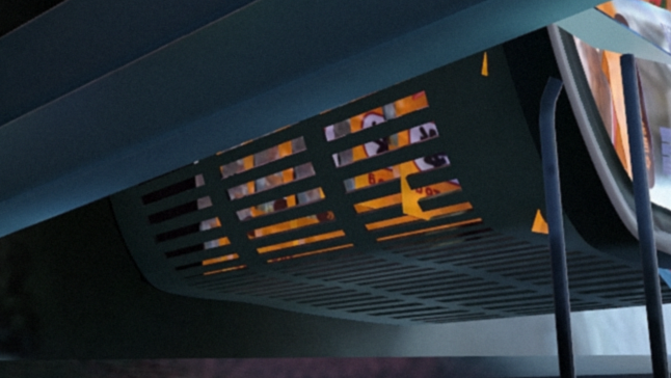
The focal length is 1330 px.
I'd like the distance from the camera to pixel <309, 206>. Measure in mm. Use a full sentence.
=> The distance from the camera to pixel <309, 206> is 758 mm.
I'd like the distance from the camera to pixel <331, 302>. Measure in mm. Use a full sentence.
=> The distance from the camera to pixel <331, 302> is 956 mm.
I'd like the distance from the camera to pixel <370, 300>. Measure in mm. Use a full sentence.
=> The distance from the camera to pixel <370, 300> is 934 mm.
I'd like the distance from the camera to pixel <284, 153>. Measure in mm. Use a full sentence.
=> The distance from the camera to pixel <284, 153> is 841 mm.
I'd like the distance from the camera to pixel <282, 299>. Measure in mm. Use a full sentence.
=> The distance from the camera to pixel <282, 299> is 942 mm.
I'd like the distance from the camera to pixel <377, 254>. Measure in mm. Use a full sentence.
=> The distance from the camera to pixel <377, 254> is 761 mm.
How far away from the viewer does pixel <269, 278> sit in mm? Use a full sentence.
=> From the lens, pixel <269, 278> is about 852 mm away.
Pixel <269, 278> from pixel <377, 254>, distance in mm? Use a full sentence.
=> Going straight from pixel <269, 278> to pixel <377, 254> covers 114 mm.
